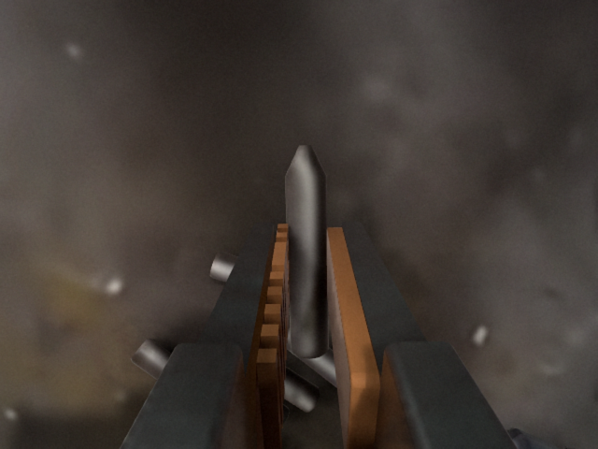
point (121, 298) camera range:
4.4 inches
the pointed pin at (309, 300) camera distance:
2.7 inches
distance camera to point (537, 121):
4.0 inches
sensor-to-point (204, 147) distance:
4.1 inches
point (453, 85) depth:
3.9 inches
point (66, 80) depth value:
4.0 inches
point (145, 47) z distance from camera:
3.9 inches
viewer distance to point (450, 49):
3.9 inches
